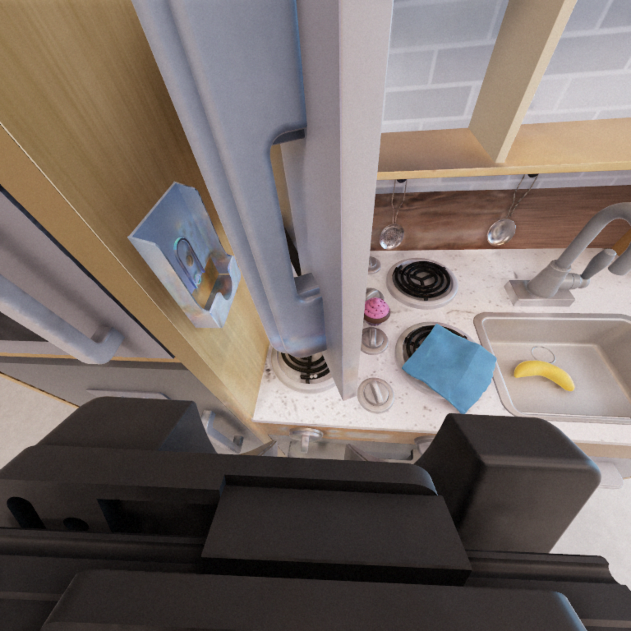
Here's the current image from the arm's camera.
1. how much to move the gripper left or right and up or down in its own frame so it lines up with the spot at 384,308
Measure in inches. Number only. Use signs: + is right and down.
(4.5, 1.6)
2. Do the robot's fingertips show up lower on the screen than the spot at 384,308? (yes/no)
Yes.
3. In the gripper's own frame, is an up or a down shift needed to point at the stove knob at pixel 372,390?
down
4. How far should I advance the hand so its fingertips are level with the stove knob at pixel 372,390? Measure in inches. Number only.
8.1
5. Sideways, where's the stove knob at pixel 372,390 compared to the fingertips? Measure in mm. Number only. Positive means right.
82
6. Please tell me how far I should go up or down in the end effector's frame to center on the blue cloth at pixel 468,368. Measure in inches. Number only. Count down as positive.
3.7
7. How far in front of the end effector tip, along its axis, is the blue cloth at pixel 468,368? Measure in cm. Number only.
21.3
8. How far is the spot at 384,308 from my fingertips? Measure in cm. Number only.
32.8
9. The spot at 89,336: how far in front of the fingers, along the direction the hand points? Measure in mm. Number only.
95
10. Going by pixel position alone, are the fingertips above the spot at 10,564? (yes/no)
Yes.
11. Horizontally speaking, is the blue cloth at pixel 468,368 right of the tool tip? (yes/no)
Yes.
